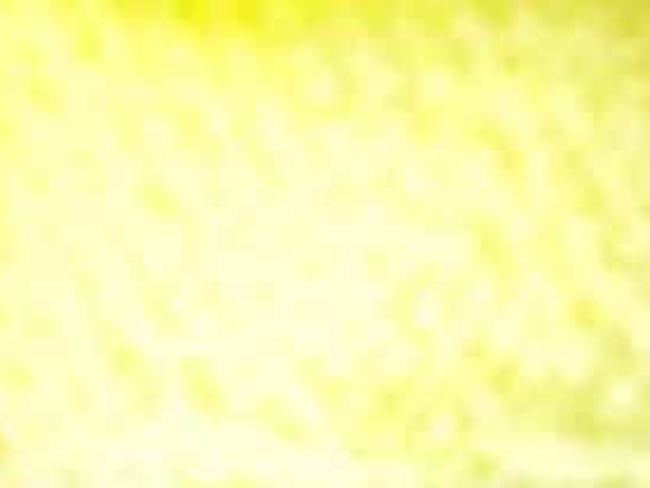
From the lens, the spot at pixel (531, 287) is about 11.1 cm away.
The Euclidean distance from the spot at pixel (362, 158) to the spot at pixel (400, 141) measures 0.3 cm.
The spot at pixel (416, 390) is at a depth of 11.0 cm.
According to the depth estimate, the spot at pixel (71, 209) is 10.8 cm from the camera.
